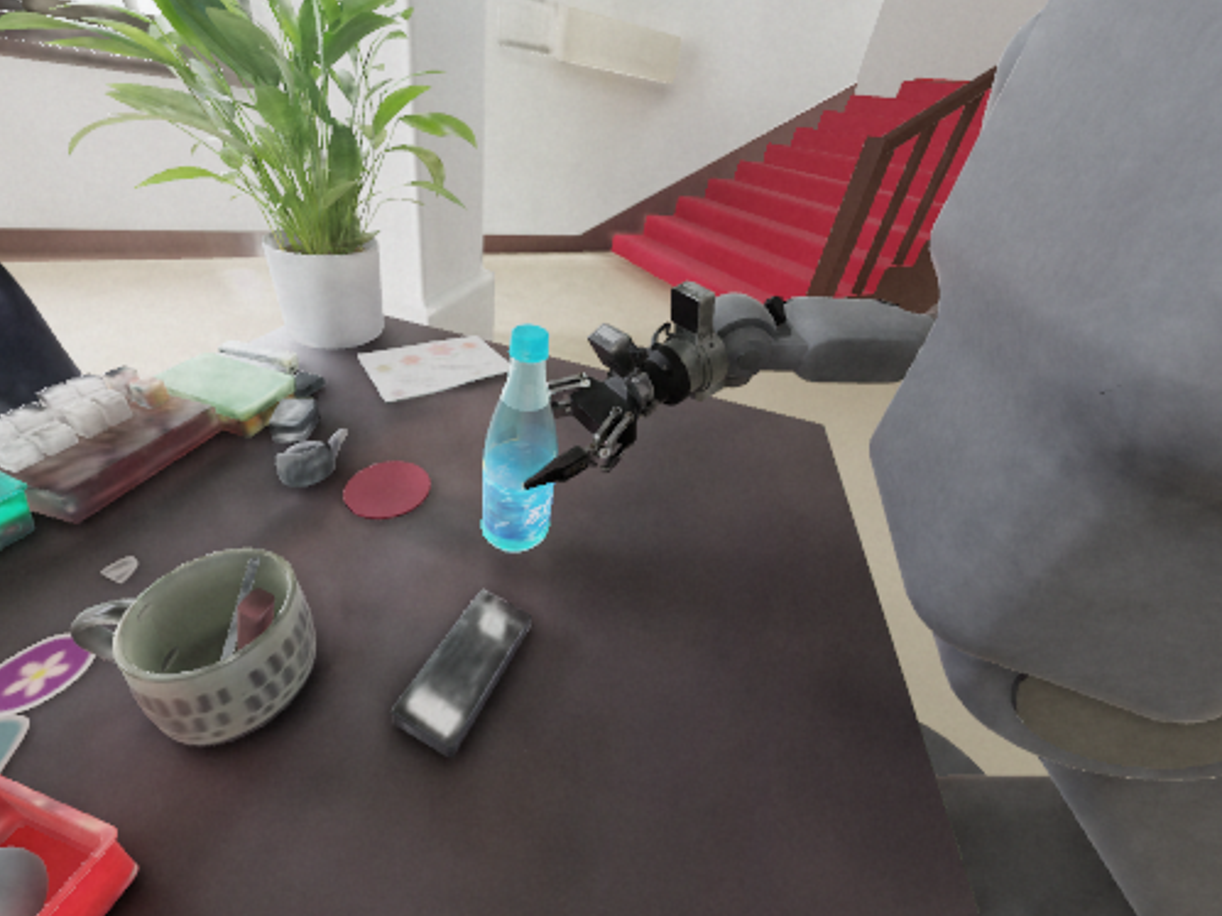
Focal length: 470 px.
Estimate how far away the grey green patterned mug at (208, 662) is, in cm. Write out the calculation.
Physical size ≈ 12.3 cm
Opposite edges: (167, 573), (243, 736)
Apparent size = sqrt((243 - 167)^2 + (736 - 573)^2) = 180 px
Distance = focal length * physical size / apparent size = 470 * 12.3 / 180 = 32.1 cm
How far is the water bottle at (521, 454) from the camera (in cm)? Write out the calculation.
Physical size ≈ 5.9 cm
Opposite edges: (485, 451), (553, 458)
Apparent size = sqrt((553 - 485)^2 + (458 - 451)^2) = 68 px
Distance = focal length * physical size / apparent size = 470 * 5.9 / 68 = 40.8 cm
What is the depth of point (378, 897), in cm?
27.8
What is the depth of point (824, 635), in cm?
46.9
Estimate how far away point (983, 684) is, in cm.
26.9
